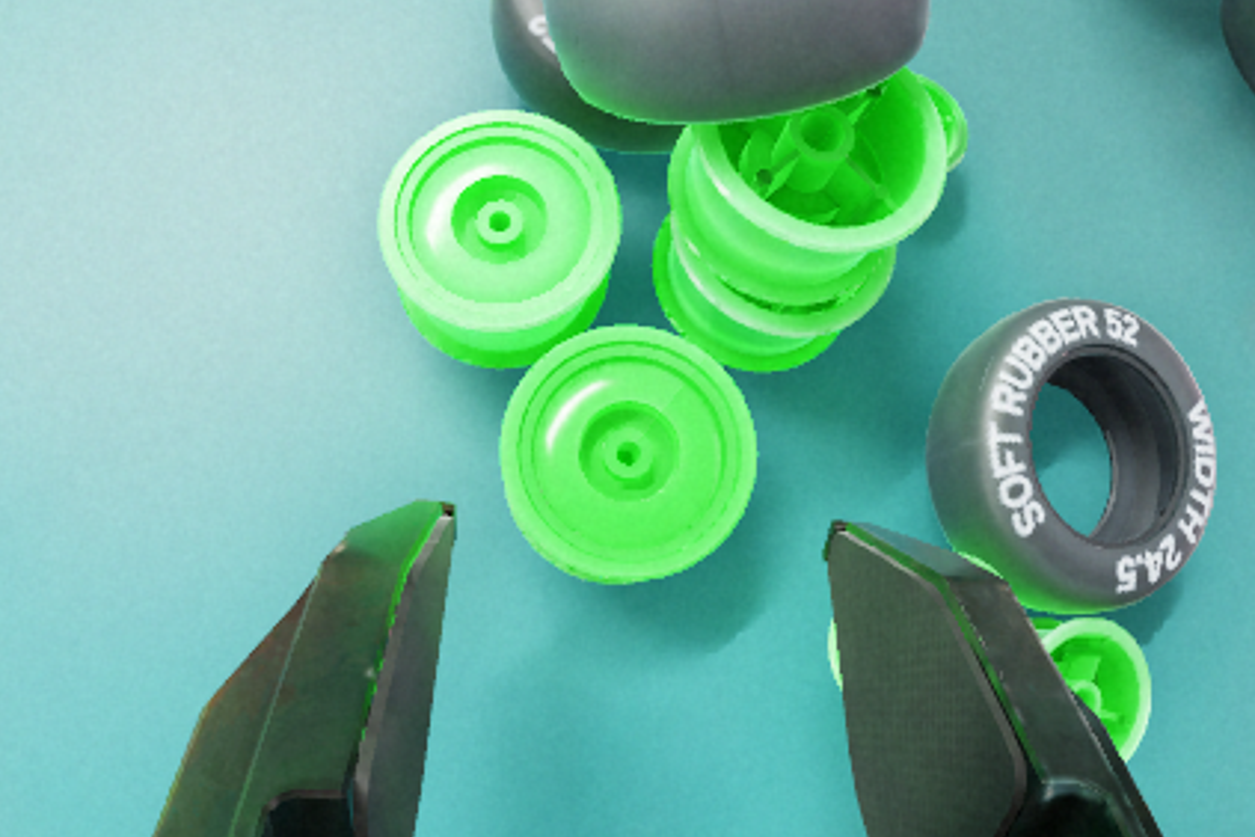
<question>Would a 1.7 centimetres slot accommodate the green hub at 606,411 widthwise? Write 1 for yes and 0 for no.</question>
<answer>0</answer>
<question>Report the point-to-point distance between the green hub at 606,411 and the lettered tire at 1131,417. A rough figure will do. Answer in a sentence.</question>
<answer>The green hub at 606,411 and the lettered tire at 1131,417 are 10 centimetres apart.</answer>
